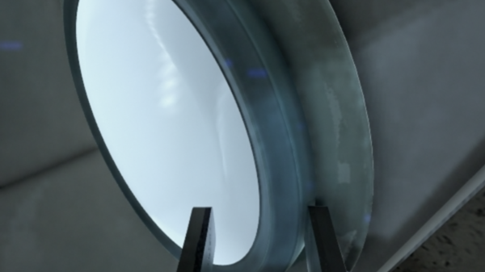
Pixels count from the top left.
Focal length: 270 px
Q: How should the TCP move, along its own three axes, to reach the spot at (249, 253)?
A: 0.5 cm left, 3.7 cm down, 1.2 cm forward.
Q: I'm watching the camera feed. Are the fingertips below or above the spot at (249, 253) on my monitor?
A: Above.
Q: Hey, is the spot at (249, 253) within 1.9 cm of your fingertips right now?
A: No.
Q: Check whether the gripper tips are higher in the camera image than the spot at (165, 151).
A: No.
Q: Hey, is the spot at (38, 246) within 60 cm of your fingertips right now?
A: Yes.
